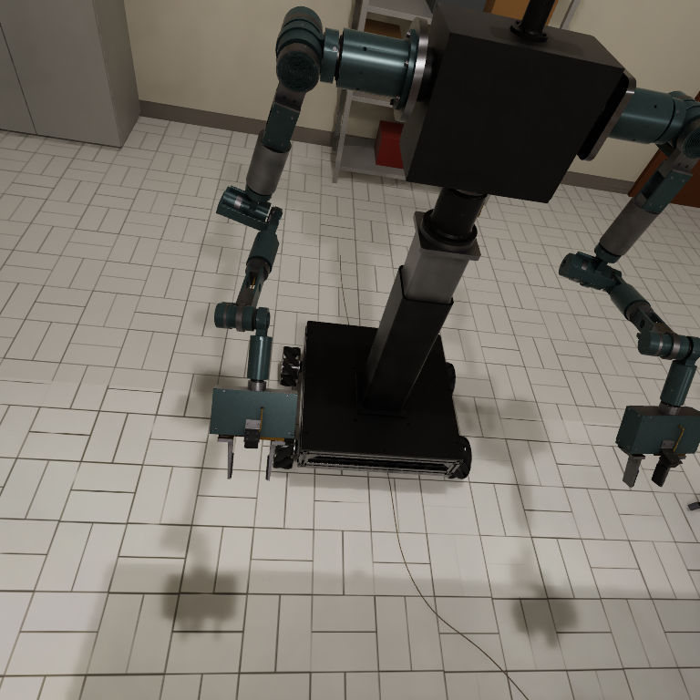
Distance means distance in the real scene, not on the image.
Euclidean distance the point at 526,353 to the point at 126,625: 1.96 m
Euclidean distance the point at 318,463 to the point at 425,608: 0.57 m
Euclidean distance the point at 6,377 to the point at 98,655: 1.05 m
